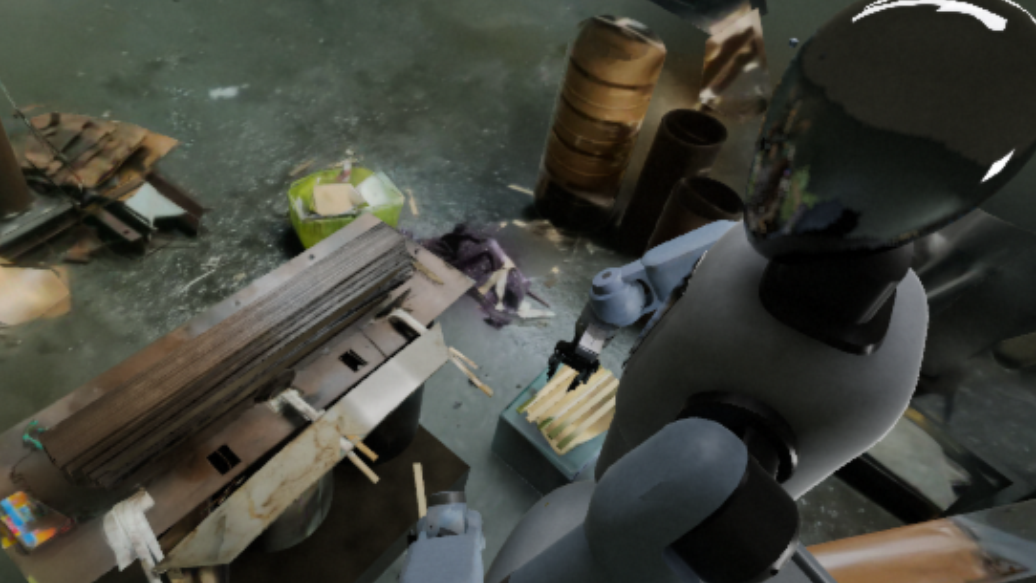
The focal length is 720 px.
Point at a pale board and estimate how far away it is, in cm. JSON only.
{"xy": [348, 423], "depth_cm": 105.7}
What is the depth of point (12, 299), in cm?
184.2
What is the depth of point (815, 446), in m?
0.598
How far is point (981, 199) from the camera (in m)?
0.506
